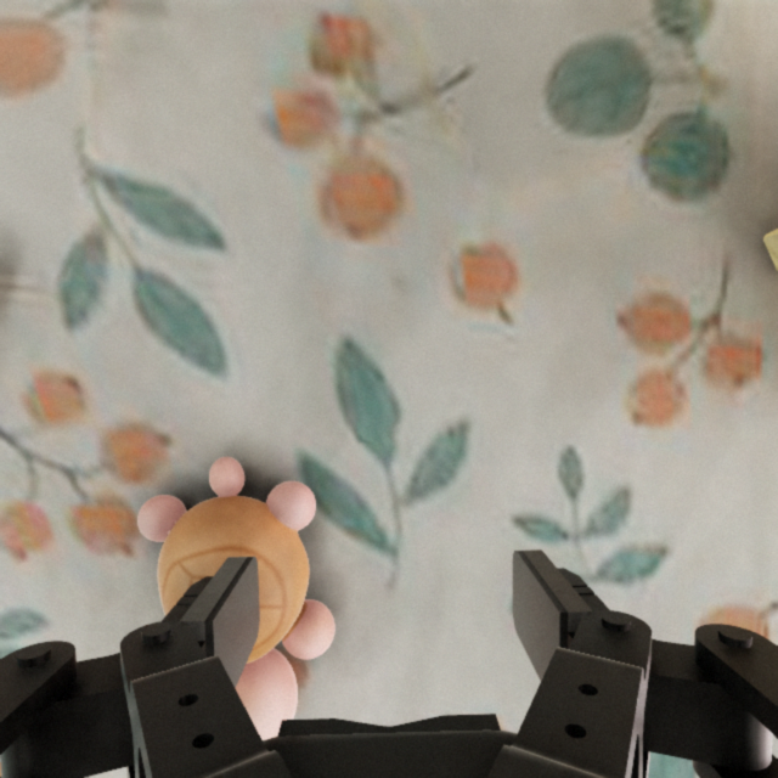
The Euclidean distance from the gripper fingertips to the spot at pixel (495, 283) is 10.2 centimeters.
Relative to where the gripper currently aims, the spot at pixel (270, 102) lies 3.7 centimeters left and 14.4 centimeters up.
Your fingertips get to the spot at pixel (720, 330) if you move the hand 11.4 centimeters right, 7.0 centimeters up and 4.3 centimeters forward.
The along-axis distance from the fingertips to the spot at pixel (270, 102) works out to 4.4 centimeters.
